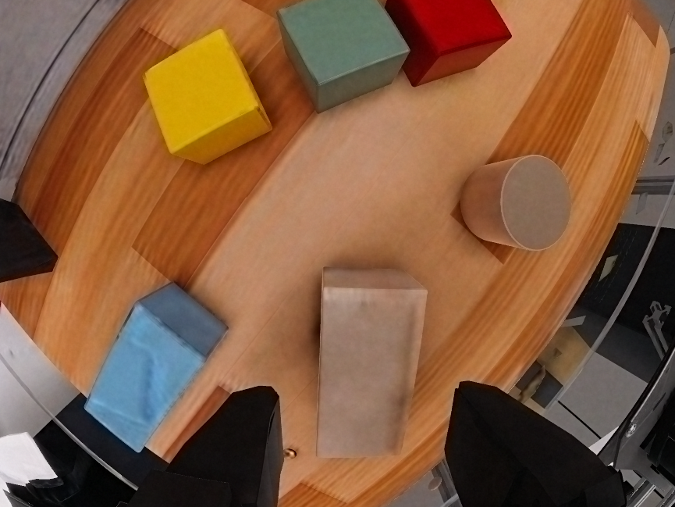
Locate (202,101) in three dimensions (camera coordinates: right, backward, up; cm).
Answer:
(-3.7, -7.7, 4.1)

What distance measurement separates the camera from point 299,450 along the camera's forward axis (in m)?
0.127

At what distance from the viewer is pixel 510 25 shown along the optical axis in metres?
0.104

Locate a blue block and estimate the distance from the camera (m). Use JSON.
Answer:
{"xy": [161, 364], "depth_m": 0.088}

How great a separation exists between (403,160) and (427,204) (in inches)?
0.70

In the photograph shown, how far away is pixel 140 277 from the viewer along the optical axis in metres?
0.113

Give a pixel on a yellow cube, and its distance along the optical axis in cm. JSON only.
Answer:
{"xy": [193, 126], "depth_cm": 7.8}

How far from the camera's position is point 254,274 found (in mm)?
115

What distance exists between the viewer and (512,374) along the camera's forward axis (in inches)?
4.99

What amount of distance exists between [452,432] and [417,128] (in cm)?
9.9

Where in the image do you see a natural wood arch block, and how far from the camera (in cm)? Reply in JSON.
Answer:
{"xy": [385, 318], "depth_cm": 8.8}

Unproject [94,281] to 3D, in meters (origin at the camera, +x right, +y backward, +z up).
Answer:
(-0.103, -0.112, -0.013)

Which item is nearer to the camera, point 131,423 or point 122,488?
point 131,423

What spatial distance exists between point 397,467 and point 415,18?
0.179 metres

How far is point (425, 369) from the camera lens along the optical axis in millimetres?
124

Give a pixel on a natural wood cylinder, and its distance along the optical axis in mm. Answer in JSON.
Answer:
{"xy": [530, 198], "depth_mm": 84}

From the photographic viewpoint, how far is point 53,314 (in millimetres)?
113

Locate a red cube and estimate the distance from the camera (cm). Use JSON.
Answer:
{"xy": [456, 41], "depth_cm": 7.7}

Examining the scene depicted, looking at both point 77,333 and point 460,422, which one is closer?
point 460,422

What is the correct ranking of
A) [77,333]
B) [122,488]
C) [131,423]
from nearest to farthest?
1. [131,423]
2. [77,333]
3. [122,488]

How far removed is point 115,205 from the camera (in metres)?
0.108

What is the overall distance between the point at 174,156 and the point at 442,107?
101mm

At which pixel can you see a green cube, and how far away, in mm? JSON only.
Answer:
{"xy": [351, 23], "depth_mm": 76}
